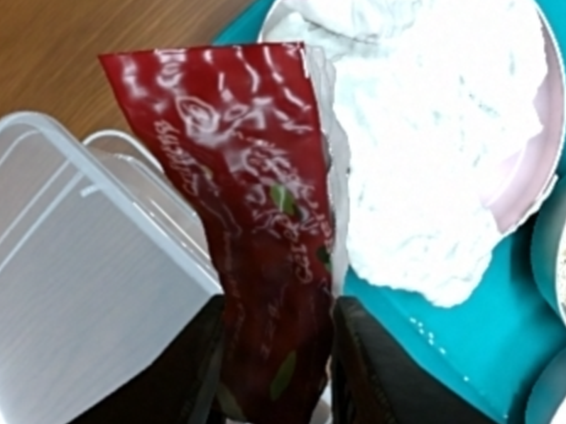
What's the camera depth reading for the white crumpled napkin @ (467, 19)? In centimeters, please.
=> Around 20.5 cm
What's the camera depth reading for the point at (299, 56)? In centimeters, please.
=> Around 8.7 cm
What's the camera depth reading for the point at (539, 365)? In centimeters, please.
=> Around 27.7 cm
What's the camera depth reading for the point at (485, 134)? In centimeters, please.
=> Around 22.2 cm
